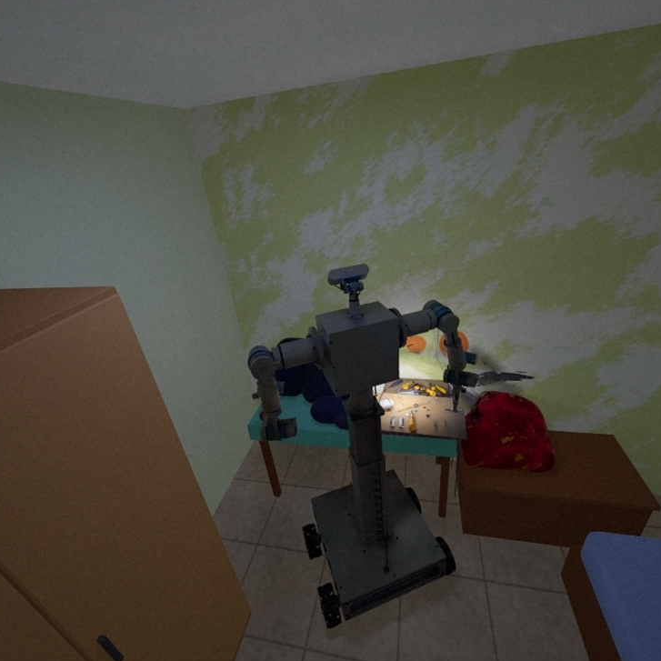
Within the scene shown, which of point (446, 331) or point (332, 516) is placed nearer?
point (446, 331)

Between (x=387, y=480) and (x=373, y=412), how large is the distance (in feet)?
3.000

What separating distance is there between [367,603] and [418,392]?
45.69 inches

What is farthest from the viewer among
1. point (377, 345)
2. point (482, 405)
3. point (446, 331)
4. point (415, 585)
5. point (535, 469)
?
point (482, 405)

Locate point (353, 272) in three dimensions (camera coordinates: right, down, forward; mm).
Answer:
(83, -211, 1249)

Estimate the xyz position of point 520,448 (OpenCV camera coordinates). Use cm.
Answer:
(103.4, 64.3, 184.6)

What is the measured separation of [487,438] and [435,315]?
37.70 inches

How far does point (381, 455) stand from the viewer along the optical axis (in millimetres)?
1573

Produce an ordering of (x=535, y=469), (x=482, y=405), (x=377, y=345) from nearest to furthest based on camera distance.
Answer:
(x=377, y=345) → (x=535, y=469) → (x=482, y=405)

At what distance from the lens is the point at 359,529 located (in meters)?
1.856

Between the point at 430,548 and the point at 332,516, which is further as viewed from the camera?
the point at 332,516

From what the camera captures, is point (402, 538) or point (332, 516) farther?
point (332, 516)

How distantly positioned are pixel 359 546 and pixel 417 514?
0.371 m

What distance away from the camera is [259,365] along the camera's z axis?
1.179 m

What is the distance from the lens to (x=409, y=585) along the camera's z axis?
171.8 centimetres

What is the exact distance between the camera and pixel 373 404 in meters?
1.461

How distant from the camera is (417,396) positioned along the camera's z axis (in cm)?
218.6

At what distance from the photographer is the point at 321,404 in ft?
6.723

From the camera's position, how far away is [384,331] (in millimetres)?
1257

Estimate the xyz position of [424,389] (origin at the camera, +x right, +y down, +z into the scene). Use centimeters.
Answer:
(60.7, 38.4, 221.6)

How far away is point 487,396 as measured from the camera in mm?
2134

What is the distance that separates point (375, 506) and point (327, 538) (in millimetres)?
368

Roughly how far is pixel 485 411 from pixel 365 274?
1.313m
